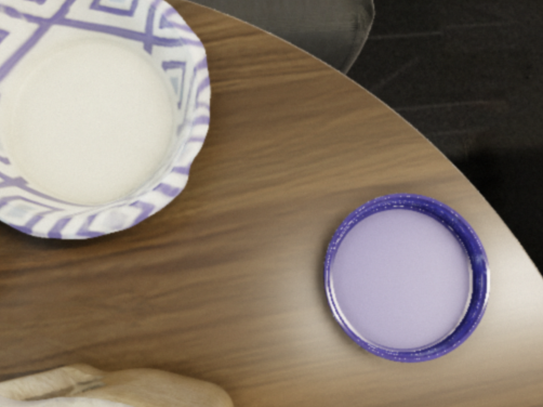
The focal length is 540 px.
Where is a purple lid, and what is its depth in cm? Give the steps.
Location: (437, 264)
Edge pixels: (406, 193), (406, 362)
Span in the image = 362 - 193 = 169 px
Real span ≈ 9.5 cm
Distance from the camera = focal length · real span / span in the image = 540 · 9.5 / 169 = 30.4 cm
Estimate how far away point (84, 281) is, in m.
0.308
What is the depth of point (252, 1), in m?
1.037
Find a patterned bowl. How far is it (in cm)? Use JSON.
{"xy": [62, 105], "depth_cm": 32.3}
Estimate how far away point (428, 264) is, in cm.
31.9
